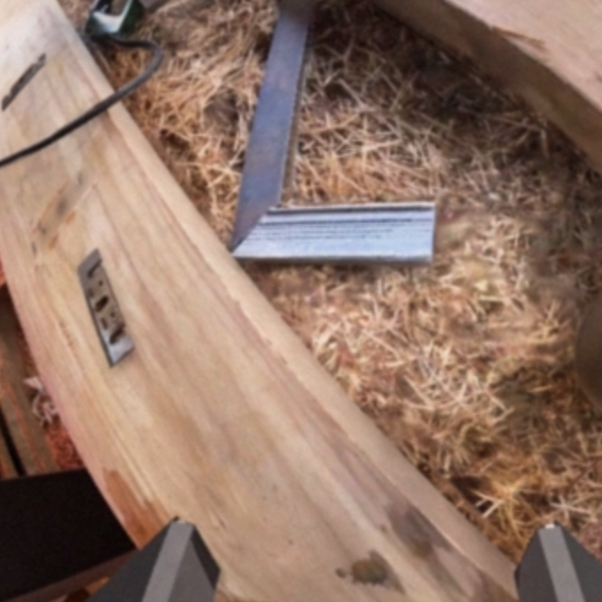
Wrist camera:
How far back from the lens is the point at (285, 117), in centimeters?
32.6
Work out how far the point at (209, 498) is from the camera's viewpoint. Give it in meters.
0.234
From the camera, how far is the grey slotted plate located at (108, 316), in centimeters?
27.2
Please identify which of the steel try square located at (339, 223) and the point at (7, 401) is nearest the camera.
steel try square located at (339, 223)
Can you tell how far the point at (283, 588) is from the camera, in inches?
8.3
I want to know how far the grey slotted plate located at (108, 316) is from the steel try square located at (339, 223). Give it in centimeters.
16.9
